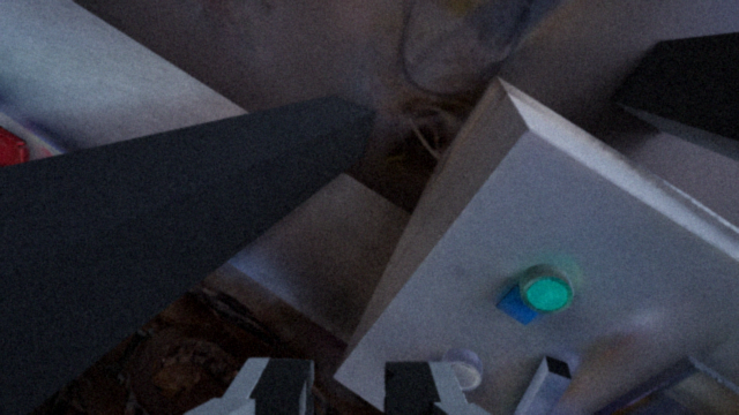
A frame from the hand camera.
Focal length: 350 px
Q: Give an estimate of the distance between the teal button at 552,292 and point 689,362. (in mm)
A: 90 millimetres
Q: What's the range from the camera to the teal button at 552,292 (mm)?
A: 207 millimetres
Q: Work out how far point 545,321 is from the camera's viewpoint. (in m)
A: 0.229 metres
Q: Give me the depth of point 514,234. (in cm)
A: 21.4 centimetres
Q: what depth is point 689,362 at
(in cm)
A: 20.6 centimetres
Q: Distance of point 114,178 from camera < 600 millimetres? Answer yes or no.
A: yes
